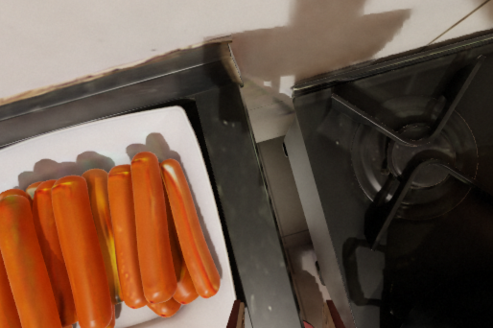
Query: In which lateral direction, left or right, does the sausage at (147, 218) sit relative to the gripper?
Result: left
Query: The pan support at (383, 218) sideways from the fingers: how far?
Result: right: 4.9 inches
Query: Figure out the distance from the fingertips to the orange sausage at (37, 314).
Result: around 7.3 inches
